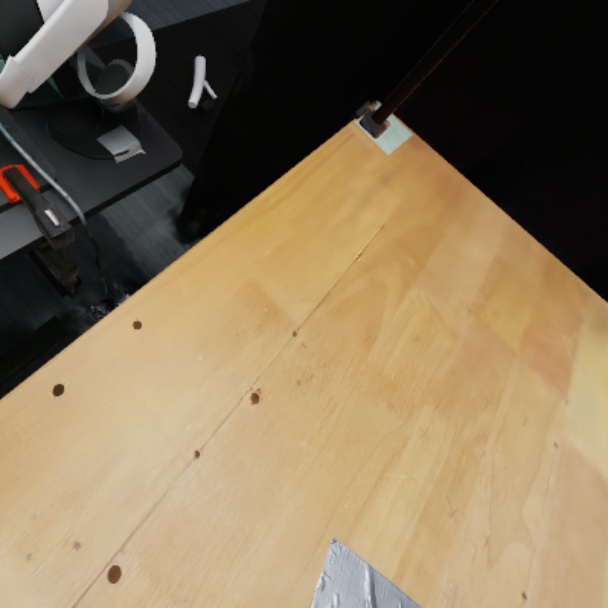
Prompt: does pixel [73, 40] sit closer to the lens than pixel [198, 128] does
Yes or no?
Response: Yes

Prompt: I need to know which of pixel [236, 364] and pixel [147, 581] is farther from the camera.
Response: Pixel [236, 364]

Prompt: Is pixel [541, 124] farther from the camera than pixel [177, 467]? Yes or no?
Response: Yes

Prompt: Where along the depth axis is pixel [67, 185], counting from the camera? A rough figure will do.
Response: 32 centimeters

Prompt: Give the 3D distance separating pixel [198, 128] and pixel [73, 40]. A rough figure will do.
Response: 139 centimeters

